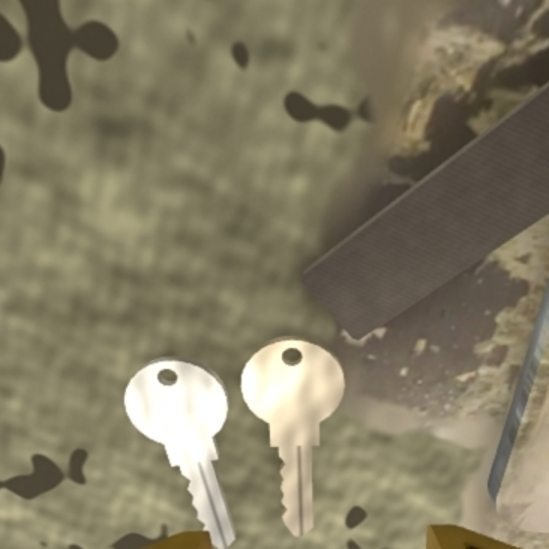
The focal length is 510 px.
If I wanted my jaws lined up with the beige key at x=288, y=404, how far would I slide sideways, in millimetres? Leave out the unit. Use signs: + is right.
-7
If I wanted my jaws lined up with the silver key at x=183, y=413, how far would I slide sideways, in millimetres? Leave out the unit. Positive means right.
-33
If I wanted my jaws lined up with the point at x=206, y=428, how far would I slide sideways, in millimetres? Leave out the unit. Positive means right.
-28
Need depth of the beige key at x=288, y=404 from the camera. Use millimetres. Leave out the unit.
126
The silver key at x=183, y=413 — how far ahead of the fingertips along the approach axis, in millimetres? Leave out the unit.
40
